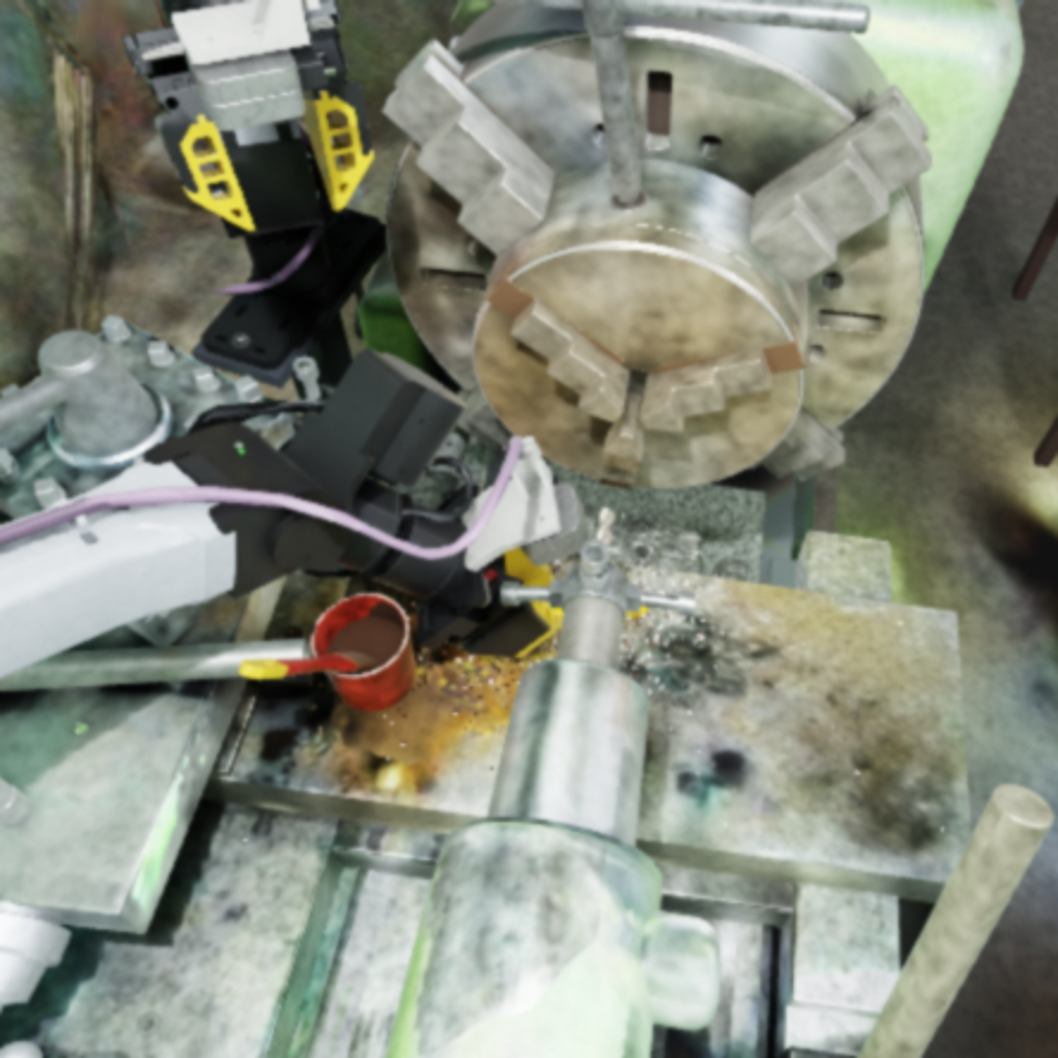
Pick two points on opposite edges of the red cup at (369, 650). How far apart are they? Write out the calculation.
True size ~ 8.0 cm
Edges: (338, 601), (401, 700)
Size in the image = sqrt((401 - 338)**2 + (700 - 601)**2) = 117 px
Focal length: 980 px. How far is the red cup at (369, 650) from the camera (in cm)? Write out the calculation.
Depth = focal length * true size / size in the image = 980 * 8.0 / 117 = 67.0 cm
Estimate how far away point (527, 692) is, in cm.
51.3
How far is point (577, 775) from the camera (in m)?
0.48
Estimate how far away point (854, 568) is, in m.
0.82
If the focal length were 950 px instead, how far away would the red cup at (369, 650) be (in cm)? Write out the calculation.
Depth = focal length * true size / size in the image = 950 * 8.0 / 117 = 65.0 cm
